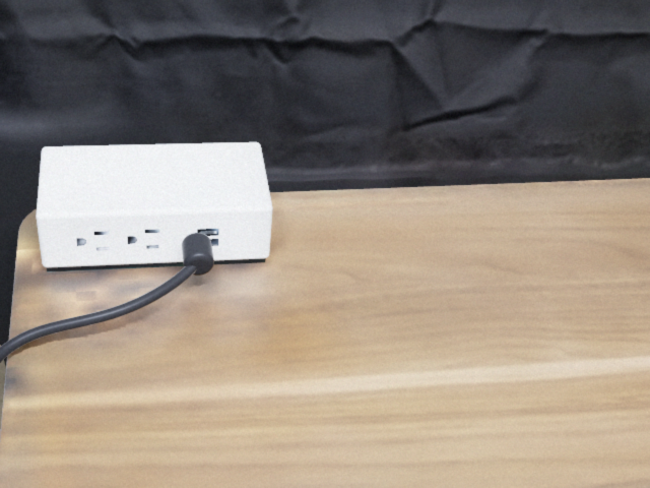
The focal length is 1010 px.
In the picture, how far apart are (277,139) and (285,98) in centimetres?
3.8

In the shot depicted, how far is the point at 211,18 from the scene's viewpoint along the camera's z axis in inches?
27.61

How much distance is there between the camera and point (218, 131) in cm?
76.6

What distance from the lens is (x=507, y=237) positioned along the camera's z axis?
0.687m

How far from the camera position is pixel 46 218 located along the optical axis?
0.593 meters

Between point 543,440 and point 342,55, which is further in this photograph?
point 342,55

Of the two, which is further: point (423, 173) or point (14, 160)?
point (423, 173)

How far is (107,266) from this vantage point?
628mm

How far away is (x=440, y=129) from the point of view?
79.8cm

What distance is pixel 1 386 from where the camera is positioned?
163.6 cm

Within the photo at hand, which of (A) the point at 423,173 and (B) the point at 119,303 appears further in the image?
(A) the point at 423,173

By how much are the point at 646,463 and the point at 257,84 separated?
1.240ft

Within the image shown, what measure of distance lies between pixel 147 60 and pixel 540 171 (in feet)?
1.108

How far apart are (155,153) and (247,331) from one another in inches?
5.26

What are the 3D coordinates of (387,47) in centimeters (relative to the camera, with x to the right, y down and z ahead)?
(4.6, -14.3, 73.8)

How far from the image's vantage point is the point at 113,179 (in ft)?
2.040

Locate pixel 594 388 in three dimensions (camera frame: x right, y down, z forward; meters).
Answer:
(0.158, 0.085, 0.594)

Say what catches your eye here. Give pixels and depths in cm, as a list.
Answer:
- white box [219, 196]: 61.8 cm
